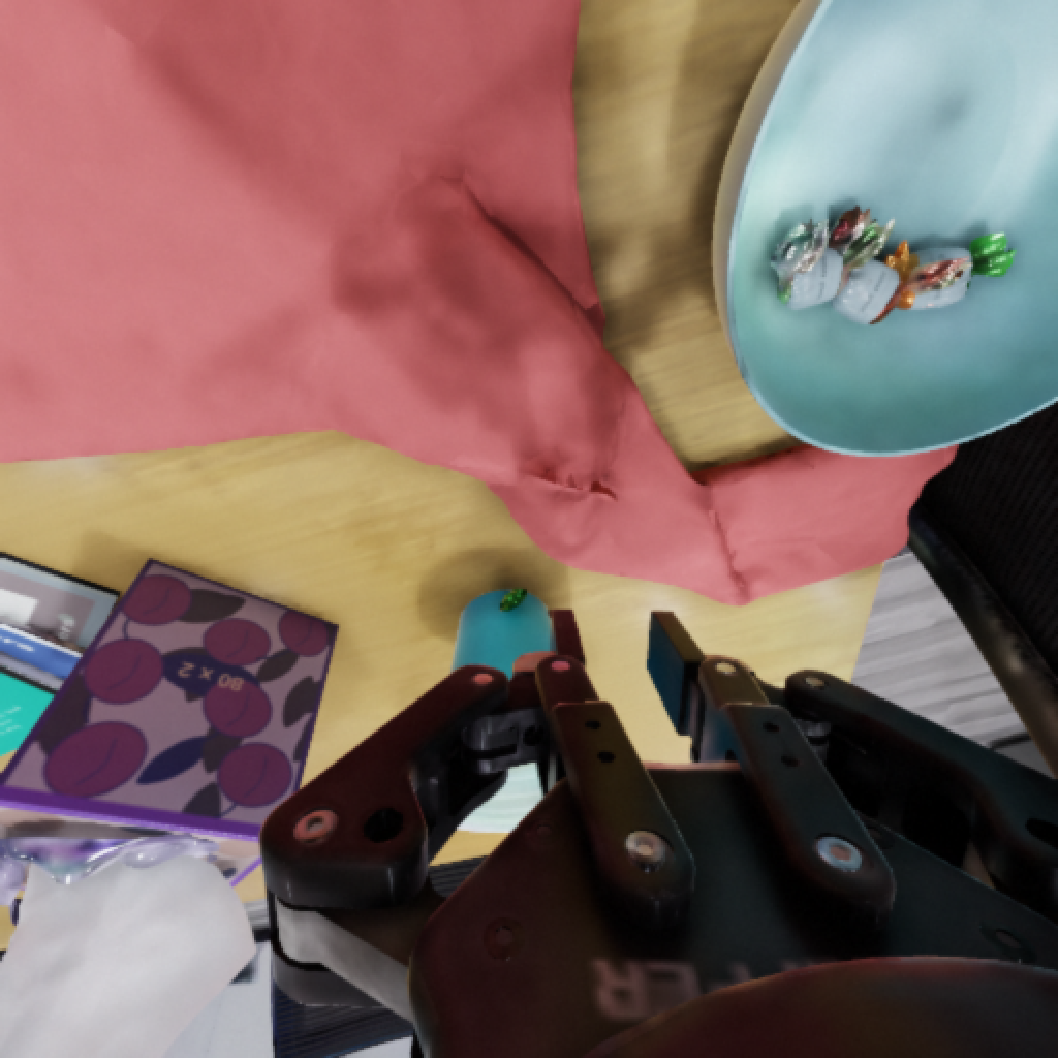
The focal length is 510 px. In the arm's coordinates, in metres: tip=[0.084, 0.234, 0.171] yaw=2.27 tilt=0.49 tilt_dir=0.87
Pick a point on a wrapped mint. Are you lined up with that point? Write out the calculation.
Wrapped mint: pixel (798, 286)
Where the gripper would land: (572, 491)
Offset right in the image ≈ 0.088 m
Offset up in the image ≈ 0.080 m
Image right, in the arm's axes = (cos(yaw), sin(yaw)) = (cos(2.27), sin(2.27)) = (-0.644, 0.765)
Image up, in the arm's axes = (-sin(yaw), cos(yaw)) = (-0.765, -0.644)
Move = offset right * image right + offset up * image up = 0.088 * (-0.644, 0.765) + 0.080 * (-0.765, -0.644) = (-0.118, 0.016) m
Target = tip + move = (0.084, 0.234) + (-0.118, 0.016) = (-0.034, 0.250) m
Distance to move = sqrt((-0.118)^2 + 0.016^2) = 0.119 m
Lined up (within 0.02 m)? 0.119 >= 0.02, so no
